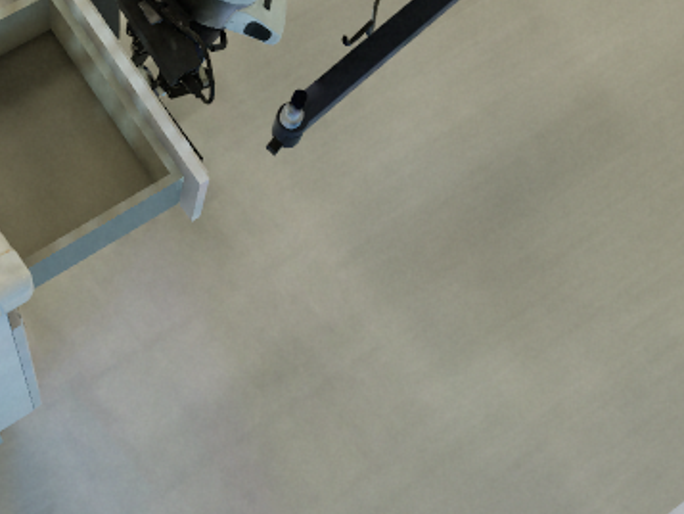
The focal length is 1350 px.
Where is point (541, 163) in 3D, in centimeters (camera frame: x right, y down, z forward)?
(37.7, -17.6, 255.8)

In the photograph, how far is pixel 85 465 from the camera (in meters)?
2.268

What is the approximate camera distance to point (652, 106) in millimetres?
2632

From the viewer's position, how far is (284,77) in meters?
2.513

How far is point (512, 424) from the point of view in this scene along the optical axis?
2.414 meters

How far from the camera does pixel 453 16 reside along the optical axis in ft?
8.552

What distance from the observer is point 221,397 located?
233.7 cm

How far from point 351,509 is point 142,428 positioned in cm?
38.2

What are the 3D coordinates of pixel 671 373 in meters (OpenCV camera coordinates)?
(0.614, 0.216, 2.493)

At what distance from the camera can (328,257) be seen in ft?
7.993

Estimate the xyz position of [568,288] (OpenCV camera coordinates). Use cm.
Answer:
(42.0, 5.9, 250.1)

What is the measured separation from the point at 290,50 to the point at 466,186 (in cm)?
41.2

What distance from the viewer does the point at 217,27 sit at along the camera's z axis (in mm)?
1490

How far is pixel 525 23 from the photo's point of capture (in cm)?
263.0

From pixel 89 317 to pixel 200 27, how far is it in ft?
3.117

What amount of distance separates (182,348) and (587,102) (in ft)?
2.995

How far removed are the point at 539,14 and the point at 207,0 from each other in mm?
1315

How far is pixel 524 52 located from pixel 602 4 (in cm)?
20.2
